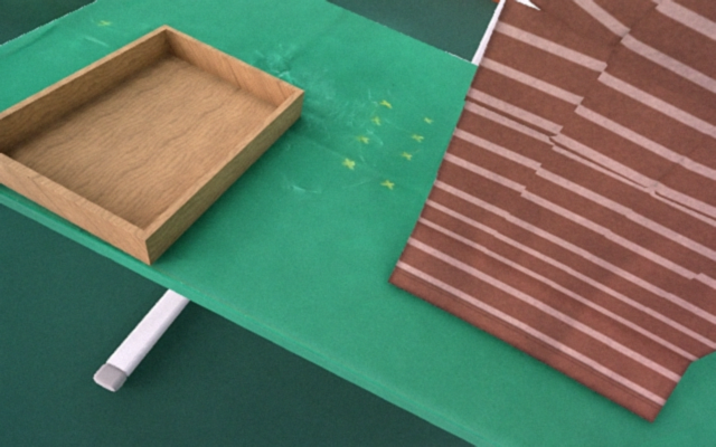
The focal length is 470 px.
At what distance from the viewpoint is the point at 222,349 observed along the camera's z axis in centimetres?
107.5

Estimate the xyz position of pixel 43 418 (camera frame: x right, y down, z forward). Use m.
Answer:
(-0.617, 0.382, 0.913)

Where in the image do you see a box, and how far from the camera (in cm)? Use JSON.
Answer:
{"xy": [176, 111], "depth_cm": 55.8}

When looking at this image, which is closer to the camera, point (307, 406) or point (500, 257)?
point (500, 257)

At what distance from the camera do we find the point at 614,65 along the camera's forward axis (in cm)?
28.9

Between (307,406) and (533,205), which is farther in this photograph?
(307,406)

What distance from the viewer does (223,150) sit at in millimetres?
534

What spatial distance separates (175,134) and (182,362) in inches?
26.59

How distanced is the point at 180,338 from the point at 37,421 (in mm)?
298

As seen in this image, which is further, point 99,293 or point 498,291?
point 99,293

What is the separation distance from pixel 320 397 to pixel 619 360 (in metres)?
0.749

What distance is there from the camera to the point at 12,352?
0.975 m

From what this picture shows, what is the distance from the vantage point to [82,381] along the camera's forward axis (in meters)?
0.969

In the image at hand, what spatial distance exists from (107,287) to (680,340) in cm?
112.3

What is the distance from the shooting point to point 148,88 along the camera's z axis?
1.877 ft

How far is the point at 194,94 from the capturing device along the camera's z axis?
584 mm

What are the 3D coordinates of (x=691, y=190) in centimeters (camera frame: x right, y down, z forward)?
(23.0, -2.3, 32.2)

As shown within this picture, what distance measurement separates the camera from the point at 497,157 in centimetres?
37.1
